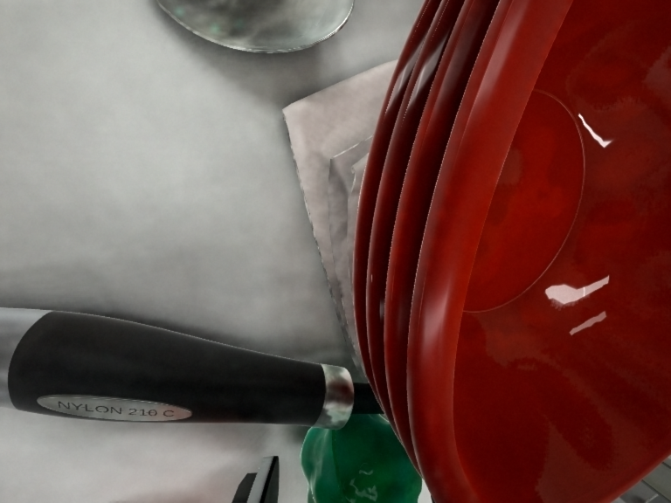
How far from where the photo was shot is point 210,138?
0.082 metres

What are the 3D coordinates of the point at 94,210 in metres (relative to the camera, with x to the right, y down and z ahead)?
(-0.076, -0.013, 0.078)

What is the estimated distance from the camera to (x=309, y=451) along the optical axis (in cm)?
11.2

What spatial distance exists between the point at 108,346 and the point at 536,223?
0.519ft

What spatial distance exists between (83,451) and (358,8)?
193 millimetres

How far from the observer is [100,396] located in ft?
0.219

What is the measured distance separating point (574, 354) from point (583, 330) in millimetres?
12

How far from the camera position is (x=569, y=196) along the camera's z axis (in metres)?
0.108

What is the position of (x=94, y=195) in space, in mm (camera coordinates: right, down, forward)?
(-75, -18, 77)

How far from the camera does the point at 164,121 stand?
0.078 meters

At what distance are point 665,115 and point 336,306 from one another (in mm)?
142

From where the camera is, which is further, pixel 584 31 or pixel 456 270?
pixel 584 31

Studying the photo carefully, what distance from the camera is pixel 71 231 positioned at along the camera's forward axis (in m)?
0.078

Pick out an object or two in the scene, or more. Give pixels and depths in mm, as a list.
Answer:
- black serving spoon (108, 360): 68 mm

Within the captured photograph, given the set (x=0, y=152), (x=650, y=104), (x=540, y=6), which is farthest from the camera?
(x=650, y=104)

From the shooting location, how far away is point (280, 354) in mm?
111

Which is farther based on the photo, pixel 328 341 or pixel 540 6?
pixel 328 341

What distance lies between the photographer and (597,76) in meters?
0.085
